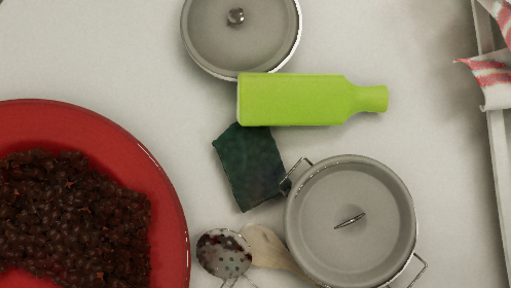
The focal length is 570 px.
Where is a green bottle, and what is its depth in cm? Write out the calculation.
Pixel: (278, 94)
Opposite edges: (237, 98), (388, 98)
Size in pixels = 388 − 237 = 151 px
True size ≈ 12.1 cm
Distance = focal length × true size / size in pixels = 570 × 12.1 / 151 = 45.7 cm
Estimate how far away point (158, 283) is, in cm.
43.9
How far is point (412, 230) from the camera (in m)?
0.425
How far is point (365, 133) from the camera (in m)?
0.477
